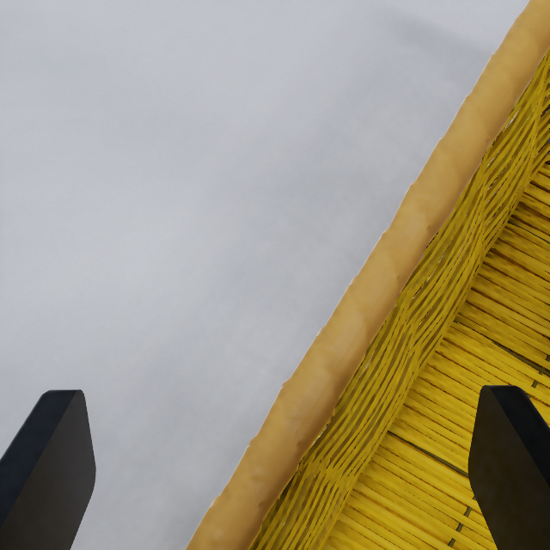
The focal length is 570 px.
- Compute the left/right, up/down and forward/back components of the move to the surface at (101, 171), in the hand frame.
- 68 millimeters left, 16 millimeters up, 127 millimeters forward
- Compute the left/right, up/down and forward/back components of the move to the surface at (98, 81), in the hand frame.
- 73 millimeters left, 47 millimeters up, 151 millimeters forward
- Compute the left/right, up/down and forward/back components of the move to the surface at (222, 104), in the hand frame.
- 23 millimeters left, 38 millimeters up, 146 millimeters forward
